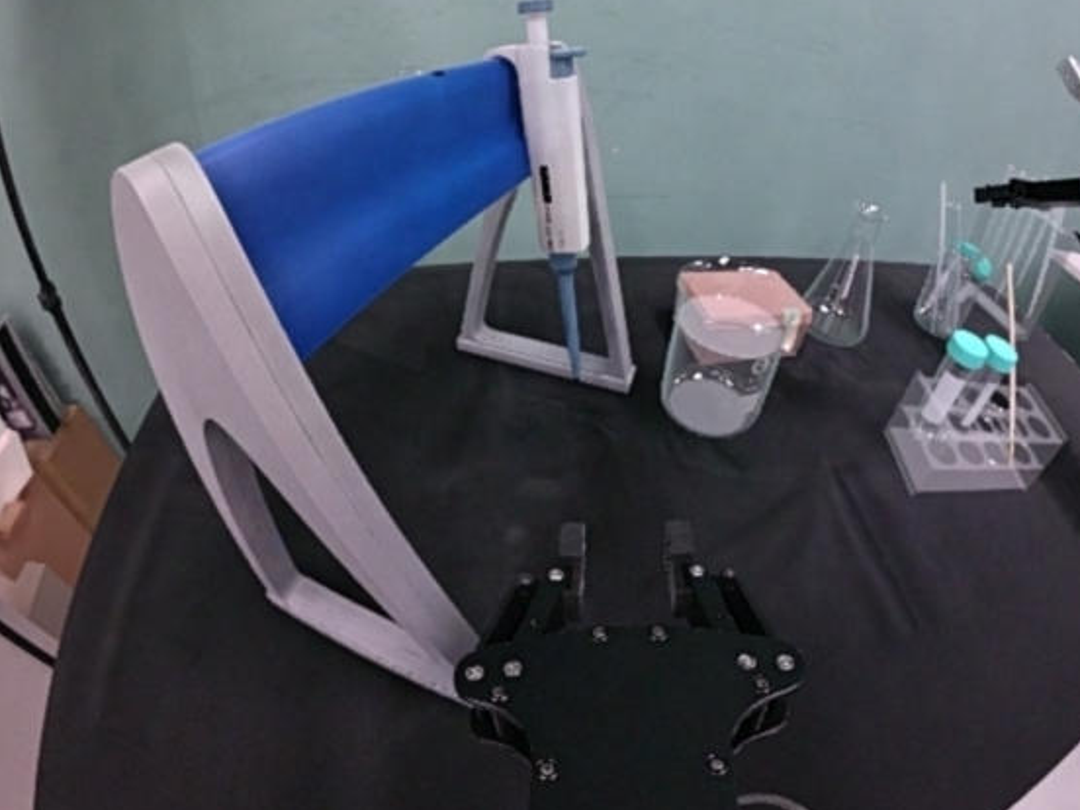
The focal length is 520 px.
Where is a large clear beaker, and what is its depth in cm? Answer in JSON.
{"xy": [752, 331], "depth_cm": 32.9}
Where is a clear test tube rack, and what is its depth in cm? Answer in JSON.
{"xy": [977, 452], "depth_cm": 39.1}
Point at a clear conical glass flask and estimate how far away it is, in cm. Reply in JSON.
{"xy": [852, 300], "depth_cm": 48.2}
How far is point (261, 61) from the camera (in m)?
0.569
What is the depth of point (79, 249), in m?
0.638
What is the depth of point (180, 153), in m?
0.089
